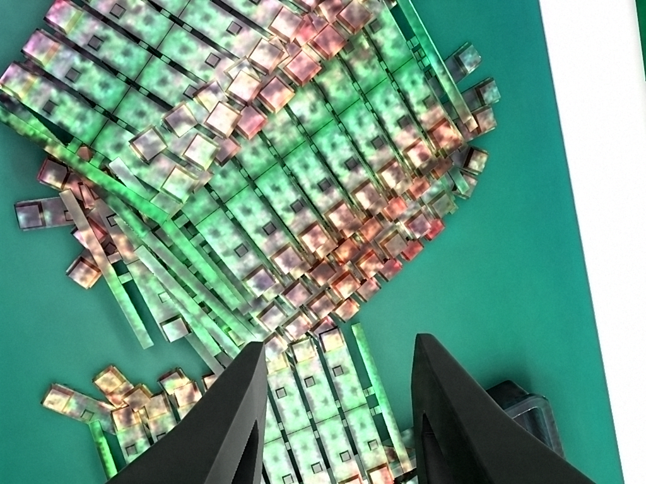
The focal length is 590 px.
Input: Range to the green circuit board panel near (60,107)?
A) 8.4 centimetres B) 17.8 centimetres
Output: B)
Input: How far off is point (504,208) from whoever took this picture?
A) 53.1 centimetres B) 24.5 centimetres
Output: B)
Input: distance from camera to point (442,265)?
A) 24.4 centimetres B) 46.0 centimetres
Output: A)
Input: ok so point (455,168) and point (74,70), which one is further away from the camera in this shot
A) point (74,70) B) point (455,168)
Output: B)
